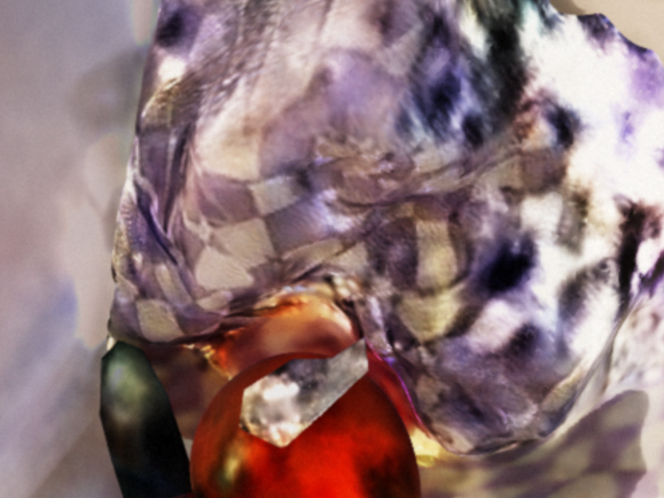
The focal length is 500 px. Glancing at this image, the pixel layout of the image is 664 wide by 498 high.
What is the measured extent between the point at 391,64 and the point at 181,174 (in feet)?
0.20

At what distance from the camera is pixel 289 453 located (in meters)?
0.13

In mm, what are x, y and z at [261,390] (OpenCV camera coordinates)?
(-18, 36, 128)

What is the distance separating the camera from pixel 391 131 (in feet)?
0.36

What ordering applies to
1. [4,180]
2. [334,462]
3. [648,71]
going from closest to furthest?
[4,180]
[334,462]
[648,71]

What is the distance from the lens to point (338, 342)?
17.9 centimetres

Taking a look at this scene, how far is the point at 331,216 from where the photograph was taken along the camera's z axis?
131mm

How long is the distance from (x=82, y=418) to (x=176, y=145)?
10.3 centimetres

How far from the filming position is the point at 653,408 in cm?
17.1

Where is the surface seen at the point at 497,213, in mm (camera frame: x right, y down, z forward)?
(45, -10, 141)

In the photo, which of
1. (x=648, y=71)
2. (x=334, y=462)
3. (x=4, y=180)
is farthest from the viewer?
(x=648, y=71)

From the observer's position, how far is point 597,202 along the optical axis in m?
0.14

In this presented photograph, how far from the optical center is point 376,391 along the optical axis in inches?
6.00

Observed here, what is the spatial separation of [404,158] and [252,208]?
0.04m

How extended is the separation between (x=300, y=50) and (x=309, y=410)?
87 mm

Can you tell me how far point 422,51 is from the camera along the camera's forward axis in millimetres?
111

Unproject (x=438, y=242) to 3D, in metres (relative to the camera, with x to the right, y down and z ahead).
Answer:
(0.029, -0.002, 0.142)

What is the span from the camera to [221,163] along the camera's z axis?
0.12 m

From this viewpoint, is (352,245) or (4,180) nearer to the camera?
(4,180)

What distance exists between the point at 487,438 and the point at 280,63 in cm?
11.3

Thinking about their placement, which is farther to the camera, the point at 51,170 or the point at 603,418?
the point at 603,418

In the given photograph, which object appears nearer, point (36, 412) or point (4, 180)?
point (4, 180)

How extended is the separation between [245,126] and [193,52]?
0.04 metres
